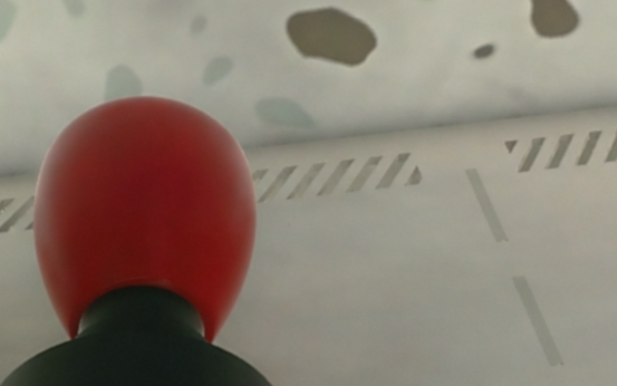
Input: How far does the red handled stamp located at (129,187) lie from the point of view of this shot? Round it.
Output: 16 cm
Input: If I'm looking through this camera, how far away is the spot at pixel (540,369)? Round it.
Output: 20 cm
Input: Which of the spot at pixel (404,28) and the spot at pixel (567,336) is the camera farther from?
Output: The spot at pixel (404,28)
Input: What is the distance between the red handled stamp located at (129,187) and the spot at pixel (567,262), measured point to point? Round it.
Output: 10 cm
